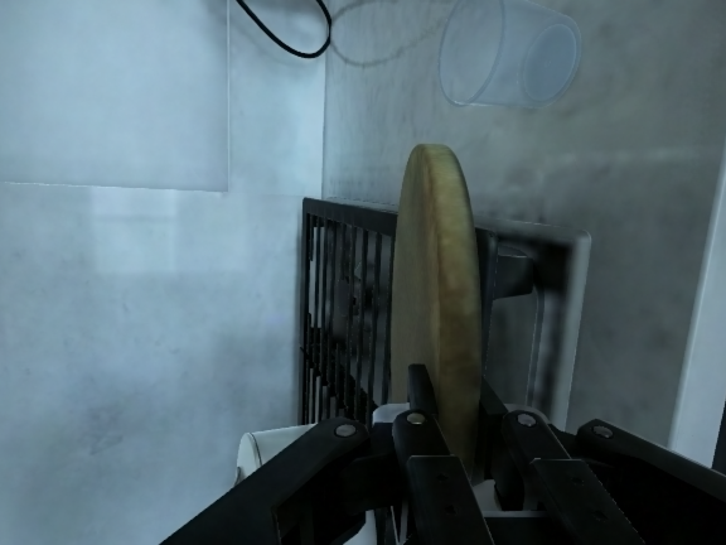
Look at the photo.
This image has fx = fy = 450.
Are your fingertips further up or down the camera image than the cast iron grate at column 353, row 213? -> down
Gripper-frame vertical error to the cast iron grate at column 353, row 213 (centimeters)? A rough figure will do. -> up by 3
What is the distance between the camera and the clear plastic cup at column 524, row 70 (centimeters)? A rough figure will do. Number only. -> 26
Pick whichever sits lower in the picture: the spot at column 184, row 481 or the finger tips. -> the spot at column 184, row 481
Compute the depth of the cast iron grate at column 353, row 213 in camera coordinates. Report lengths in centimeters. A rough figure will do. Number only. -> 51
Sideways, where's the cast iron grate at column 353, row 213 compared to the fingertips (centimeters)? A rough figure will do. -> left by 4
